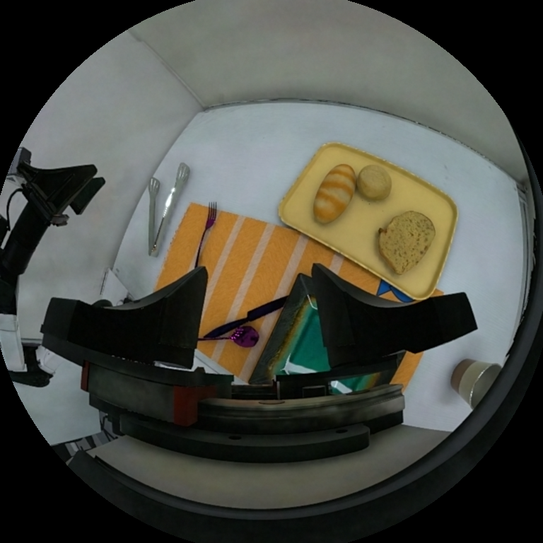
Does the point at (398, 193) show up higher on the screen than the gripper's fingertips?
yes

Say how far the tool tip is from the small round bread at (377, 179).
265 mm

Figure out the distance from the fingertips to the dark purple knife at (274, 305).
191 mm

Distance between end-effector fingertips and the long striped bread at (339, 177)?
248 mm

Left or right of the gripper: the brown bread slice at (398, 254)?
right

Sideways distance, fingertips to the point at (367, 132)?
right by 238 mm

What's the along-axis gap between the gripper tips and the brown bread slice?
65 mm

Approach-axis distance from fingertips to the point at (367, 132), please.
355 mm

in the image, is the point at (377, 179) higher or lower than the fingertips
higher

